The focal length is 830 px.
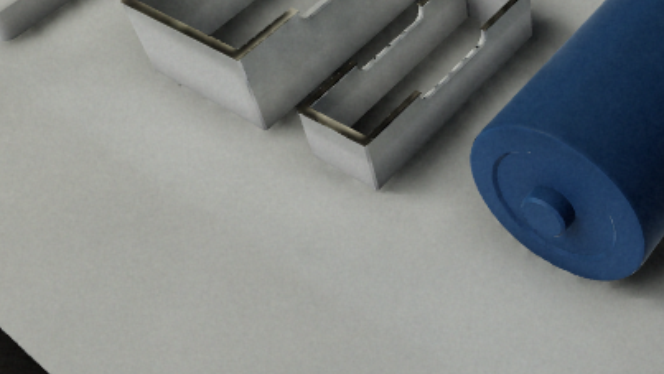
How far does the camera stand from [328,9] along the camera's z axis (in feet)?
0.583

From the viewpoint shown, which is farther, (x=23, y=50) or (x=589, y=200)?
(x=23, y=50)

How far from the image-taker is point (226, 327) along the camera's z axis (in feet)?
0.489

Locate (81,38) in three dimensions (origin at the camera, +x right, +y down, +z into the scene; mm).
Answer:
(-62, -37, 216)

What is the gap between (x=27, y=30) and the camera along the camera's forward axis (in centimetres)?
22.4

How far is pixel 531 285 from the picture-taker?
140 mm

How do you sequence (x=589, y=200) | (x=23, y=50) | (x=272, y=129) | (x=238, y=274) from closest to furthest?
(x=589, y=200) < (x=238, y=274) < (x=272, y=129) < (x=23, y=50)

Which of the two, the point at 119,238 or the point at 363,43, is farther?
the point at 363,43

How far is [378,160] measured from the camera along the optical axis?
0.516 feet

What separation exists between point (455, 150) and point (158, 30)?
0.228ft

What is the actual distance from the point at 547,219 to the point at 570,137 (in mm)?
16

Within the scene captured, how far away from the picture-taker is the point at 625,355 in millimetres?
128

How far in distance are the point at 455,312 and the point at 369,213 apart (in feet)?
0.092

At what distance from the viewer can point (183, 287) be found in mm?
157

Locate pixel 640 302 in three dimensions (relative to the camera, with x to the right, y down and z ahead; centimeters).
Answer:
(5.1, 1.9, 13.4)

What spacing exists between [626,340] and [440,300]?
3.2cm

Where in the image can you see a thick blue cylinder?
(636, 135)

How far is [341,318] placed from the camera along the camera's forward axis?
145 mm
